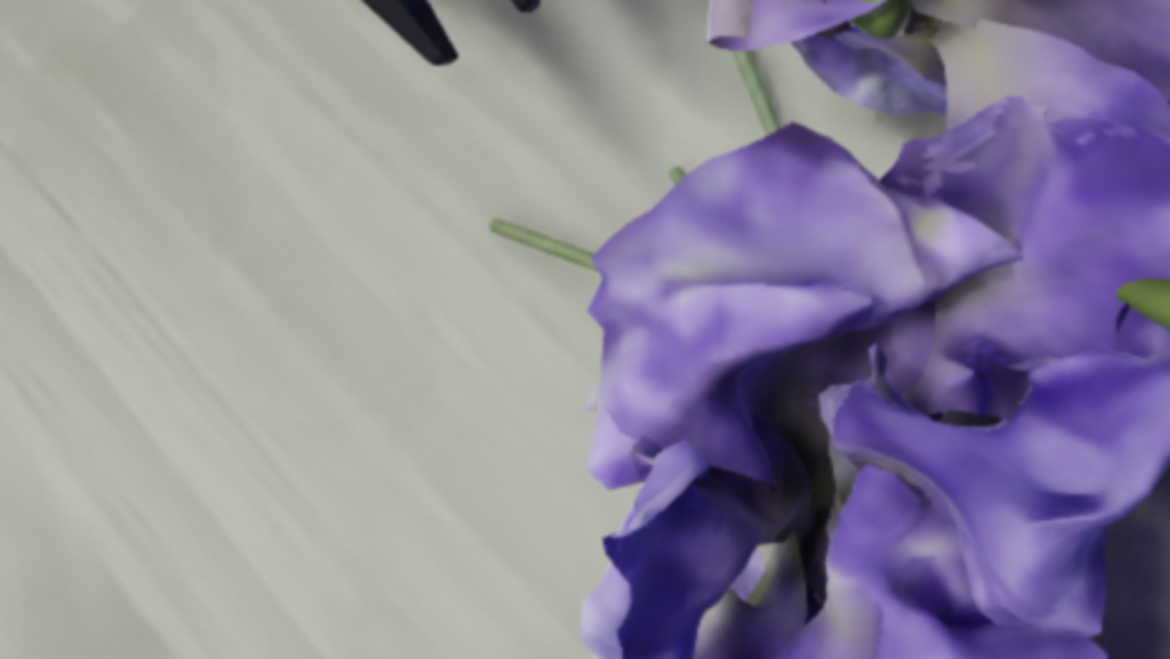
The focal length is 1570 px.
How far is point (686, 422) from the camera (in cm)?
25.5
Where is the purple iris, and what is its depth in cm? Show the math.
Location: (1023, 238)
Edge pixels: (586, 468), (1104, 554)
Span in pixels = sqrt((1104 - 586)^2 + (554 - 468)^2) = 525 px
Real span ≈ 8.3 cm
Distance = focal length * real span / span in pixels = 1570 * 8.3 / 525 = 24.8 cm
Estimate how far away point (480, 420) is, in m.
0.389
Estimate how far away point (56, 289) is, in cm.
46.5
